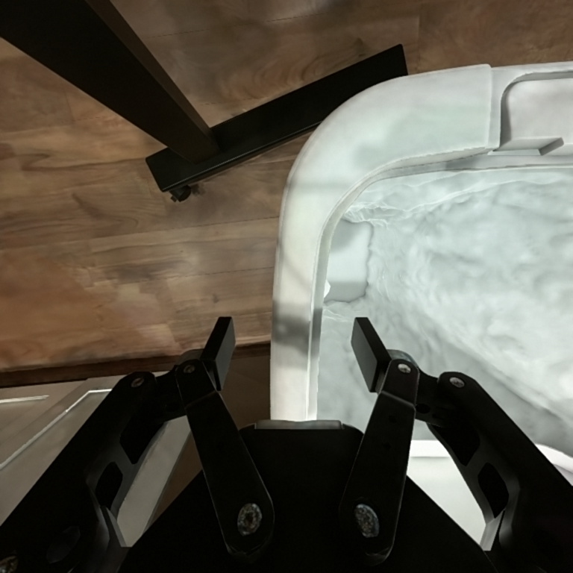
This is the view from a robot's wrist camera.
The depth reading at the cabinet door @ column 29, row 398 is 25 in.
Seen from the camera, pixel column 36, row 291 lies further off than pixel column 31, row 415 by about 6 in.
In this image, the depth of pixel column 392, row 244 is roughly 22 in.
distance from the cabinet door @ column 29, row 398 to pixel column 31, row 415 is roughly 5 in
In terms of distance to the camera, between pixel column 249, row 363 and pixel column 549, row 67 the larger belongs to pixel column 249, row 363.
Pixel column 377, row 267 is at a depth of 25 in.
